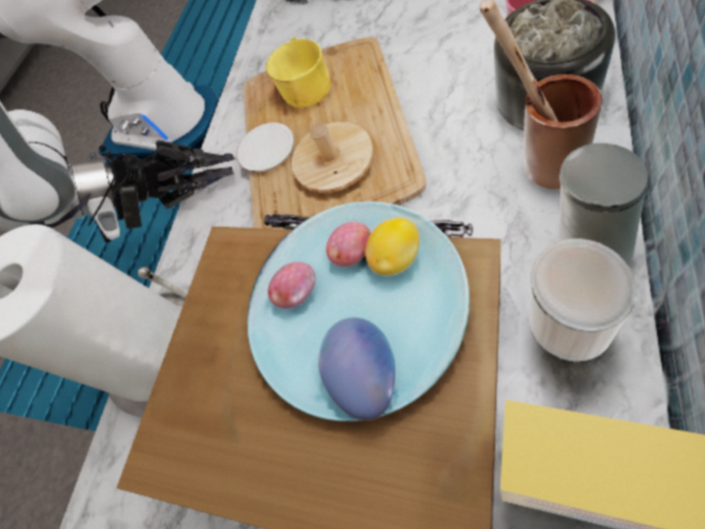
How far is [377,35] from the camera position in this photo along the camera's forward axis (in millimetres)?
969

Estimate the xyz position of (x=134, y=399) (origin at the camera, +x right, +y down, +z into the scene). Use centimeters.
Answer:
(-31.2, 18.6, 71.8)

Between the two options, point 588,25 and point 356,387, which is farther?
point 588,25

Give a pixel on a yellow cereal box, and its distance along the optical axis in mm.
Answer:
[648,474], 314 mm

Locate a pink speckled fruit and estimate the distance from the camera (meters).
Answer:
(291,280), 0.566 meters

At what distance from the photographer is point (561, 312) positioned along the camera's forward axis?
0.512 meters

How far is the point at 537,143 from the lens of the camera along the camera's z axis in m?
0.643

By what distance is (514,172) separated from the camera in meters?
0.753

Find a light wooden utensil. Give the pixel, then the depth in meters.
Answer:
(489, 12), 0.500 meters

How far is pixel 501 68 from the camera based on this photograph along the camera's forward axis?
698 mm

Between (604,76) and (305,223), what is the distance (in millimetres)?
487

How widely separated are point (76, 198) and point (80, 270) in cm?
24.3

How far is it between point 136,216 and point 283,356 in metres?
0.374

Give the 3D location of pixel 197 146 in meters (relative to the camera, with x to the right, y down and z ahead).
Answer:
(-0.338, -0.264, 1.023)

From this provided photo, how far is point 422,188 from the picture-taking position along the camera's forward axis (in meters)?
0.766

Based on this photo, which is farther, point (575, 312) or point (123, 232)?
point (123, 232)

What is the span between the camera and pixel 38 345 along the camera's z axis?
52.1 cm

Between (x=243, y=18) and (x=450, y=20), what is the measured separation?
593 mm

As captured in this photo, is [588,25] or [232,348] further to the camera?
[588,25]

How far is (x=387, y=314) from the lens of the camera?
56.3cm
